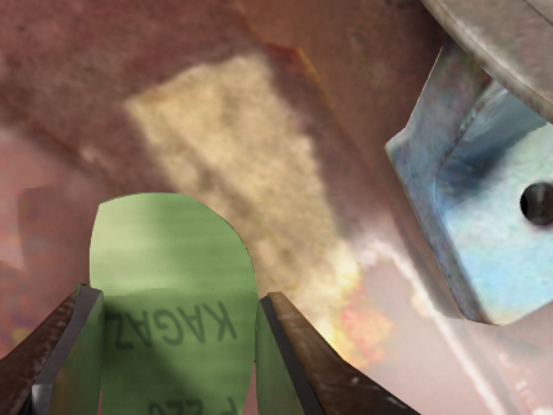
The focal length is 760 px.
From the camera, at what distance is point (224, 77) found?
18.5 centimetres

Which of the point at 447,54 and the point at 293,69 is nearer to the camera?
the point at 447,54

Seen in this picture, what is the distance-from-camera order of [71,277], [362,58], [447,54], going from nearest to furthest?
[447,54] < [71,277] < [362,58]

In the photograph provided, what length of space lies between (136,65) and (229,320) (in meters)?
0.067

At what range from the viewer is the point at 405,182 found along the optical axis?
19.1 cm

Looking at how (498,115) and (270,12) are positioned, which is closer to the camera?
(498,115)

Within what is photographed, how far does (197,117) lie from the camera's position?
0.599 feet

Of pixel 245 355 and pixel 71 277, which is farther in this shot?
pixel 71 277

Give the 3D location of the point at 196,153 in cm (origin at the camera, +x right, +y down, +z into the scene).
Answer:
(-1.9, -1.3, 18.2)

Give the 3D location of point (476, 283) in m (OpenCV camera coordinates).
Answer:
(0.047, 0.018, 0.183)

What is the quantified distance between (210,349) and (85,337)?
0.130 ft

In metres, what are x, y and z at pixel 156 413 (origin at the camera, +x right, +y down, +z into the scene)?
(-0.024, 0.042, 0.151)

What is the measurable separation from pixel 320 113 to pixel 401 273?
4.5 cm

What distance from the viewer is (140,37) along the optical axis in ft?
0.591

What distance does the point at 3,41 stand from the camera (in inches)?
6.78

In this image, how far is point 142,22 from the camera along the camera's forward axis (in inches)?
7.11

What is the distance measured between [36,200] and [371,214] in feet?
0.269

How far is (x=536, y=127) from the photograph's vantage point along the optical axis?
18.2cm

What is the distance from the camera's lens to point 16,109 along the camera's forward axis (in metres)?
0.172

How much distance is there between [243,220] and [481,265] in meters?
0.058

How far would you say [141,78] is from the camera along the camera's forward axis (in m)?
0.180

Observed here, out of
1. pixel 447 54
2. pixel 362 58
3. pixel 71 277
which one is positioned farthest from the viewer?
pixel 362 58
